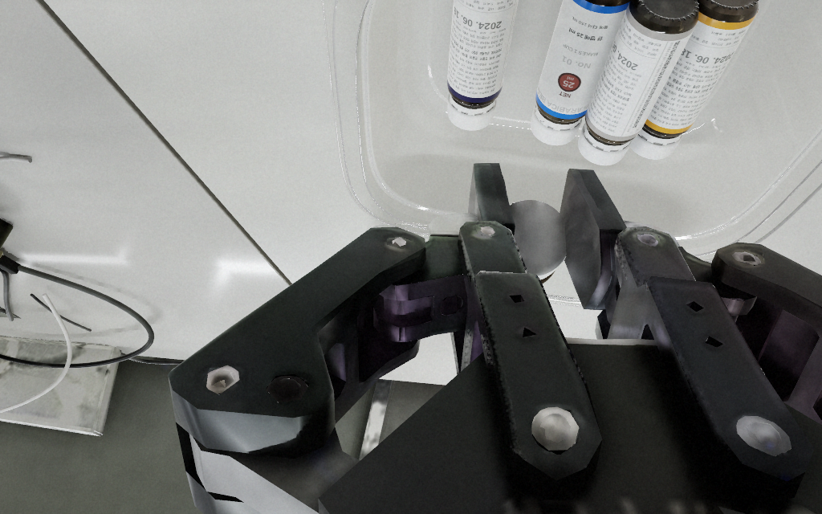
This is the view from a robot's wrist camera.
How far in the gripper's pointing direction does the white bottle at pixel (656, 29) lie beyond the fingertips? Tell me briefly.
2.5 inches ahead.

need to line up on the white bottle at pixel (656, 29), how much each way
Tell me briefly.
You'd go 1.9 inches right and 1.3 inches up.

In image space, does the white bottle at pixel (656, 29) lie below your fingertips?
No.

